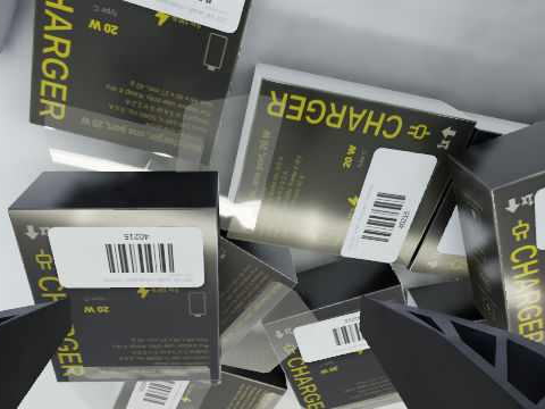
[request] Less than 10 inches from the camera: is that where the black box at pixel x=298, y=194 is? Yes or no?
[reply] yes
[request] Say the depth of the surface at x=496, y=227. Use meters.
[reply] Maybe 0.163 meters.
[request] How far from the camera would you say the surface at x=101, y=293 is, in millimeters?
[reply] Somewhere near 161 millimeters.
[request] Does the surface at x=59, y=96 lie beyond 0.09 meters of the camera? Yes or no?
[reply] yes
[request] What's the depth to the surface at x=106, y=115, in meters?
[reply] Roughly 0.161 meters from the viewpoint.
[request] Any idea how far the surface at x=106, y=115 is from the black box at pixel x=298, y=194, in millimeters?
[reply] Around 86 millimeters, point to point.
